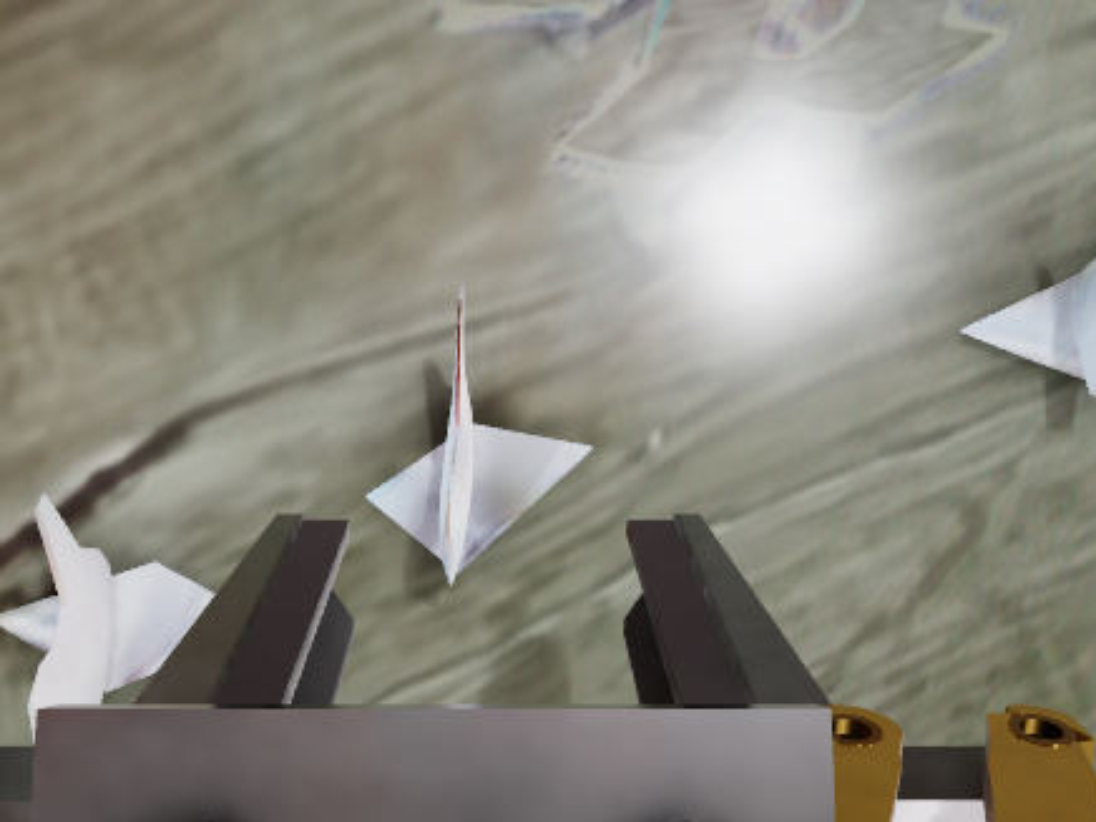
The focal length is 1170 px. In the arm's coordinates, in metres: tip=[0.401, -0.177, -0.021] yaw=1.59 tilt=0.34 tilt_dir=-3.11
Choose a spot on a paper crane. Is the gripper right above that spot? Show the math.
Paper crane: pixel (1077, 312)
Where the gripper would land: (493, 560)
Gap right in the image ≈ 0.127 m
Gap up in the image ≈ 0.054 m
Image right, in the arm's axes = (cos(yaw), sin(yaw)) = (cos(1.59), sin(1.59)) = (-0.019, 1.000)
Image up, in the arm's axes = (-sin(yaw), cos(yaw)) = (-1.000, -0.019)
Move = gap right × image right + gap up × image up = 0.127 × (-0.019, 1.000) + 0.054 × (-1.000, -0.019) = (-0.056, 0.126) m
Goal = tip + move = (0.401, -0.177) + (-0.056, 0.126) = (0.345, -0.051) m
Length of the move = √((-0.056)² + 0.126²) = 0.138 m
Lined up (within 0.02 m)? 0.138 ≥ 0.02, so no
